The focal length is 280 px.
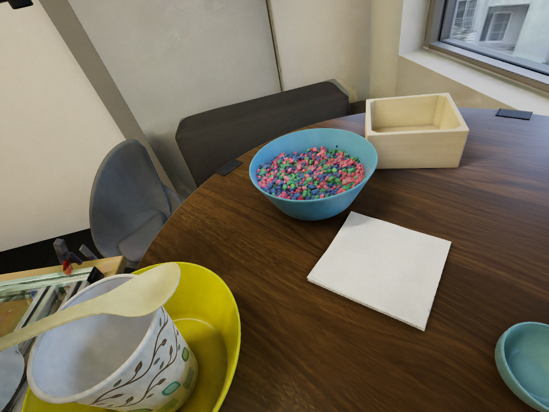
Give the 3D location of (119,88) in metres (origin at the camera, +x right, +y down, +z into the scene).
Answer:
(-0.916, -0.692, 1.628)

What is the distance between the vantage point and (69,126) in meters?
1.730

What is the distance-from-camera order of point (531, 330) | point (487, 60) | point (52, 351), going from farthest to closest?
point (487, 60) → point (531, 330) → point (52, 351)

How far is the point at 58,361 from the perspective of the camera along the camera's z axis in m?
0.197

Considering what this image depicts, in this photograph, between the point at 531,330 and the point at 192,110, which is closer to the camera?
the point at 531,330

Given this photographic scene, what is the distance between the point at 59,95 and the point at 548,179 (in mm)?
2134

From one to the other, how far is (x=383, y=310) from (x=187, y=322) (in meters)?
0.208

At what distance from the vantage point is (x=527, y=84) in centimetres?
94.6

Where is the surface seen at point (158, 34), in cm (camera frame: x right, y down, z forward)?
(-62.6, -92.7, 148.9)

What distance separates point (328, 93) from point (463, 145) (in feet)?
3.725

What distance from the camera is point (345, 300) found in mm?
295

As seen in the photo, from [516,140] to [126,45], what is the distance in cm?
176.8

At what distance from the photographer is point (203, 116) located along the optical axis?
4.968ft

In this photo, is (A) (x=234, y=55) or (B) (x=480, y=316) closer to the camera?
(B) (x=480, y=316)

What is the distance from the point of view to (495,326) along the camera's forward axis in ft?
0.827

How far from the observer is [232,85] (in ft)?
5.632

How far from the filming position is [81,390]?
0.199 m

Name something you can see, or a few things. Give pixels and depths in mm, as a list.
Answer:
- wooden box (399, 132): 400 mm
- wooden spoon (154, 282): 190 mm
- white napkin (390, 275): 303 mm
- blue bowl (289, 141): 449 mm
